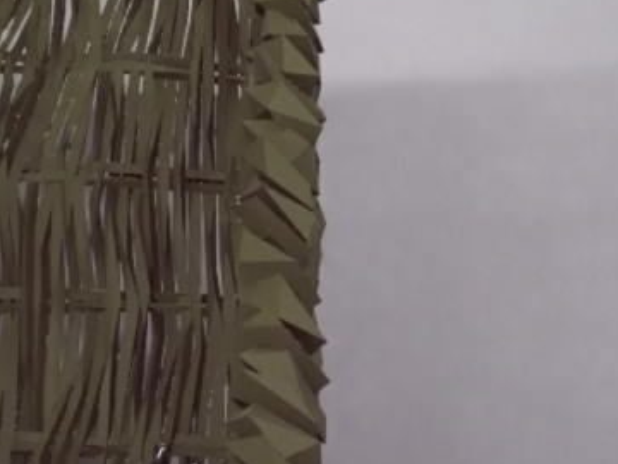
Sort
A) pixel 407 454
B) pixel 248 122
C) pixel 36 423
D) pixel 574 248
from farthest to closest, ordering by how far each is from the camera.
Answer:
1. pixel 574 248
2. pixel 407 454
3. pixel 36 423
4. pixel 248 122

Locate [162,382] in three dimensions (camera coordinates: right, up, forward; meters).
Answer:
(-0.026, -0.026, 0.201)

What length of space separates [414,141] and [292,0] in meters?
0.205

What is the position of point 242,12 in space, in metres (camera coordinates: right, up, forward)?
(-0.014, 0.045, 0.239)

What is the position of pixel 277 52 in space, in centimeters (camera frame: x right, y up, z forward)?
(-0.3, 1.5, 9.4)

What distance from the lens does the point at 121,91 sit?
0.227 metres

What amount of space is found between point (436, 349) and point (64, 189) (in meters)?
0.102

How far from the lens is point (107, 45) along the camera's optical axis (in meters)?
0.234

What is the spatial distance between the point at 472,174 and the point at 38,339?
0.133 metres

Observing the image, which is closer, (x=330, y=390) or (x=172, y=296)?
(x=172, y=296)

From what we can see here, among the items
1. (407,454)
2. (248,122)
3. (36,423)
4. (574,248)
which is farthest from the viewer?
(574,248)

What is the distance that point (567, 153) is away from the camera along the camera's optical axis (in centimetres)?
29.7

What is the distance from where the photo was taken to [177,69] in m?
0.230

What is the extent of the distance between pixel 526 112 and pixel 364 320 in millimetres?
72

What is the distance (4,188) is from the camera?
21.7 centimetres

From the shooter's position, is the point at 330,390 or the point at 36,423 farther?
the point at 330,390

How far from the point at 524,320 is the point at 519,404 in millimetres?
21

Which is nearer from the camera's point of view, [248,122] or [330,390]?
[248,122]

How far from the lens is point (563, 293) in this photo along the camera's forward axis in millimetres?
280

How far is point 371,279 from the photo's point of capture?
0.923ft

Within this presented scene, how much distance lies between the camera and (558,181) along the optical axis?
294 mm

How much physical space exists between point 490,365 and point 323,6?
110 millimetres

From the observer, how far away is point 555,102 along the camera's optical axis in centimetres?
30.4
